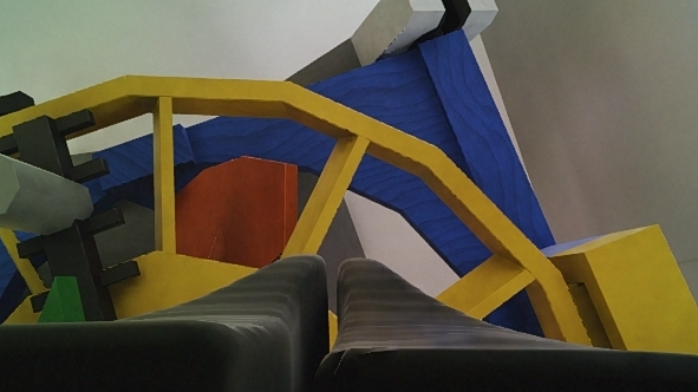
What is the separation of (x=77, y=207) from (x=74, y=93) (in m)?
0.04

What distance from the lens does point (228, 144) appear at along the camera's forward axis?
0.20 meters

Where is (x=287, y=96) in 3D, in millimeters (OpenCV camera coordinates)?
(-17, -27, 136)

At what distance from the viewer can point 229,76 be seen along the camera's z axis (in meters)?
0.35

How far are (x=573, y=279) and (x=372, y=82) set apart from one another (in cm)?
11.3

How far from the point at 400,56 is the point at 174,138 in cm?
9.7

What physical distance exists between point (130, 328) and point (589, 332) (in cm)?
13.3

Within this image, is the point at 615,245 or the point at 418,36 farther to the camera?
the point at 418,36

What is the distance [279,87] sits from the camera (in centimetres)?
13.7

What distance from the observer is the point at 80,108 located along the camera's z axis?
0.449ft

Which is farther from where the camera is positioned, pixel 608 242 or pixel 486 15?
pixel 486 15

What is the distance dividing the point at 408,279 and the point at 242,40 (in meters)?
0.21

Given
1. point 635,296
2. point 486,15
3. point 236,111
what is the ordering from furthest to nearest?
1. point 486,15
2. point 236,111
3. point 635,296

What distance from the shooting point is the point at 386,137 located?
13.4cm

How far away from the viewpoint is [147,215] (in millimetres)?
284

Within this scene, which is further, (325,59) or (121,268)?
(325,59)

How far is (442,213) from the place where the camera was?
7.75 inches

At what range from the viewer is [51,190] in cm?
11.2

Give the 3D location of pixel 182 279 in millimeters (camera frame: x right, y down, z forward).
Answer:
(-42, 21, 128)

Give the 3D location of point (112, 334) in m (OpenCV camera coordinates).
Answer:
(-0.009, 0.005, 0.019)

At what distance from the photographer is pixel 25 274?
12.9 centimetres

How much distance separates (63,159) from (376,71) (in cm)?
12.2

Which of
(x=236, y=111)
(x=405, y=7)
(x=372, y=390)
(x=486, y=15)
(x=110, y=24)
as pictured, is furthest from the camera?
(x=110, y=24)
